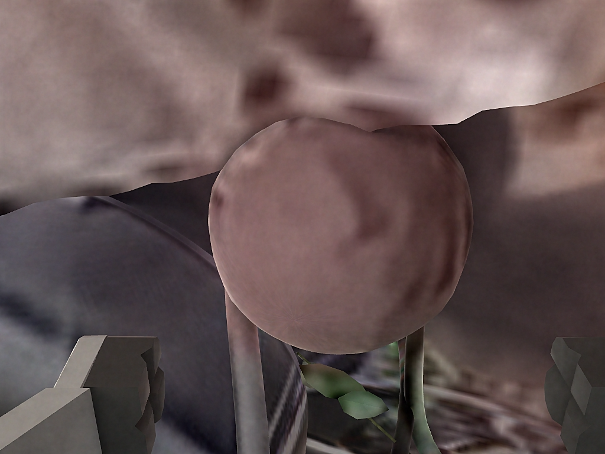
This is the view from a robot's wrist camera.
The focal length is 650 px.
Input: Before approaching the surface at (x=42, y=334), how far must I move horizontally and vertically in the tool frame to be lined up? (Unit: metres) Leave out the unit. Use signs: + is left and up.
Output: [+0.087, -0.031]
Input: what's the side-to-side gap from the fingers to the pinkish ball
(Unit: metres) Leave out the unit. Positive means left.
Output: +0.005
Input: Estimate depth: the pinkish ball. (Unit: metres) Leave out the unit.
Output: 0.142
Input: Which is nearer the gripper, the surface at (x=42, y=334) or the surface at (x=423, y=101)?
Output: surface at (x=423, y=101)
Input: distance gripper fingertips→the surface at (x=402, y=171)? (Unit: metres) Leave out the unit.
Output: 0.043
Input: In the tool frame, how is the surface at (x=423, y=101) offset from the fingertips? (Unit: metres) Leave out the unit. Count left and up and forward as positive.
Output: [-0.015, +0.045, +0.028]
